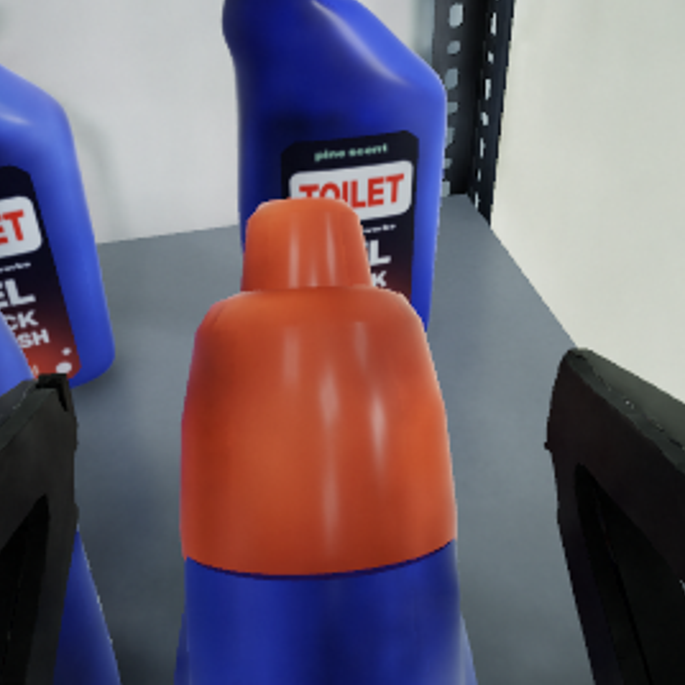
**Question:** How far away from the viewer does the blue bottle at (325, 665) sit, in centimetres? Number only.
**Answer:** 8.0

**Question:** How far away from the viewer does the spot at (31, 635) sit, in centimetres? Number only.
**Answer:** 8.6

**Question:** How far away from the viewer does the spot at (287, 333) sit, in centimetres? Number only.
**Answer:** 8.4

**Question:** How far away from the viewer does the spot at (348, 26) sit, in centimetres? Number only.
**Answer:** 29.4

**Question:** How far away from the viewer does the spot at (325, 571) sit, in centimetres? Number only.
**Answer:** 8.2

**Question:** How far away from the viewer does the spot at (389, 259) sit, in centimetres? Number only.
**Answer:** 36.2

